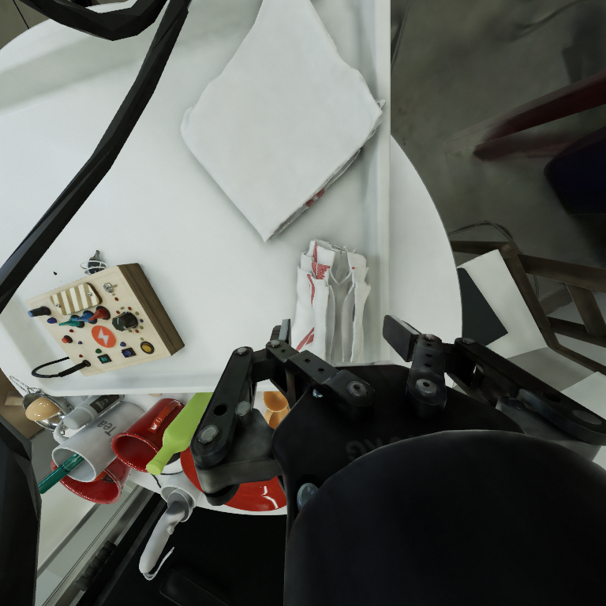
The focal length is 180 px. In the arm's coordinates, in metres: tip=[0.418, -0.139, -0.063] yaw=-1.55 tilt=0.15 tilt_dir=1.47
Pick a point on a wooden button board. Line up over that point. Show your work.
Wooden button board: pixel (125, 326)
Going straight down, the gripper lands at: (333, 310)
Offset right in the picture ≈ -0.290 m
Offset up in the picture ≈ -0.038 m
Picture right, in the arm's axes = (cos(yaw), sin(yaw)) = (cos(-1.55), sin(-1.55)) = (0.021, -1.000)
Picture up, in the arm's axes = (-sin(yaw), cos(yaw)) = (1.000, 0.021)
Move = offset right × picture right + offset up × picture up = -0.290 × (0.021, -1.000) + (-0.038) × (1.000, 0.021) = (-0.044, 0.289) m
New position = tip + move = (0.418, -0.139) + (-0.044, 0.289) = (0.374, 0.150) m
Length of the move = √((-0.044)² + 0.289²) = 0.292 m
Already lined up (within 0.02 m)? 0.292 ≥ 0.02, so no
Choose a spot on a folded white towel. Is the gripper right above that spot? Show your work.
Folded white towel: pixel (262, 98)
Going straight down, the gripper lands at: (333, 310)
Offset right in the picture ≈ -0.074 m
Offset up in the picture ≈ 0.207 m
Picture right, in the arm's axes = (cos(yaw), sin(yaw)) = (cos(-1.55), sin(-1.55)) = (0.021, -1.000)
Picture up, in the arm's axes = (-sin(yaw), cos(yaw)) = (1.000, 0.021)
Move = offset right × picture right + offset up × picture up = -0.074 × (0.021, -1.000) + 0.207 × (1.000, 0.021) = (0.205, 0.078) m
New position = tip + move = (0.418, -0.139) + (0.205, 0.078) = (0.623, -0.061) m
Length of the move = √(0.205² + 0.078²) = 0.219 m
Lined up (within 0.02 m)? 0.219 ≥ 0.02, so no
